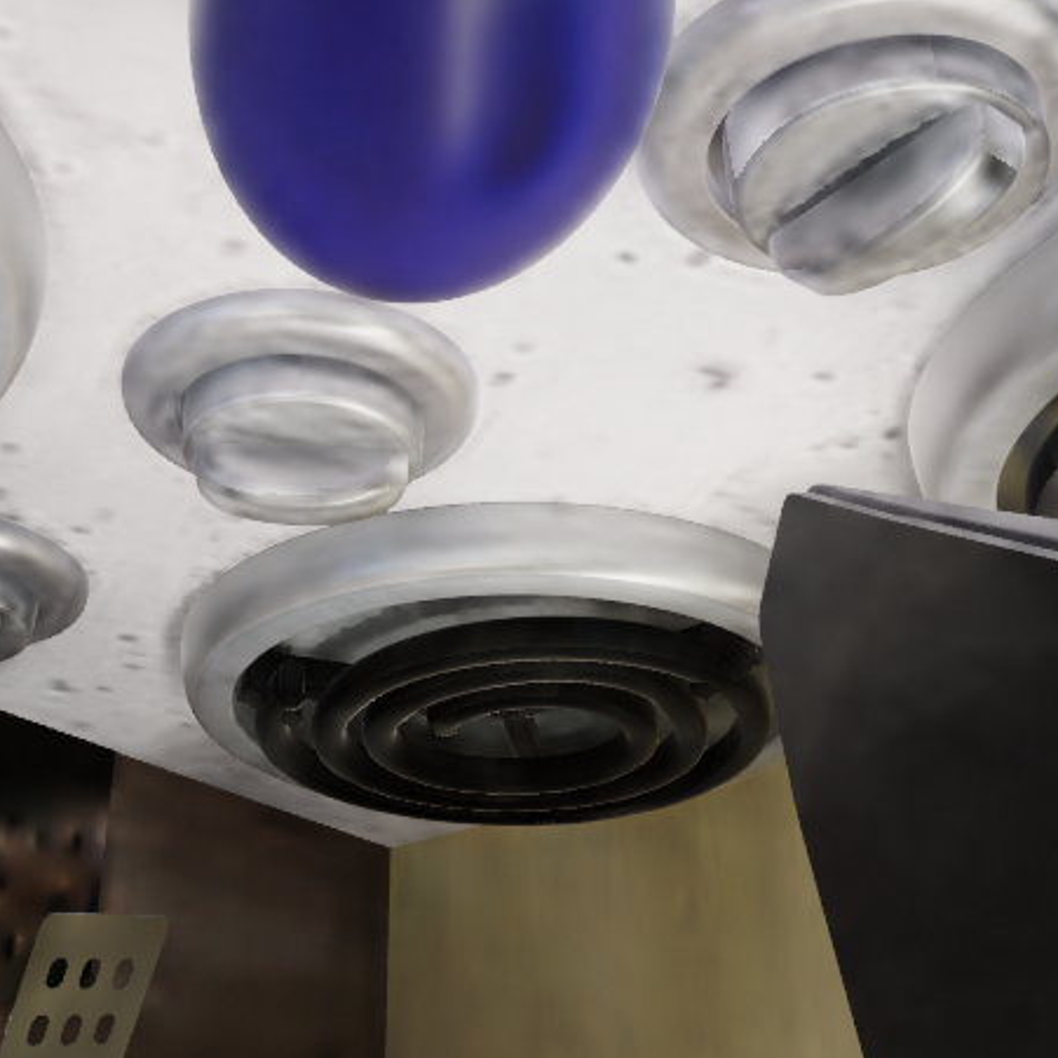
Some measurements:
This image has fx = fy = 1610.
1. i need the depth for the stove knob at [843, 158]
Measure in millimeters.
I'd say 185 mm.
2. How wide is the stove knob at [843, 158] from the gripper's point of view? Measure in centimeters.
I'd estimate 3.6 cm.
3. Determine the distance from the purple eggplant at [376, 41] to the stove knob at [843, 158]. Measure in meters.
Best guess: 0.091 m.
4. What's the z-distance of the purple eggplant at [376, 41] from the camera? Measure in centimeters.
That's 11.1 cm.
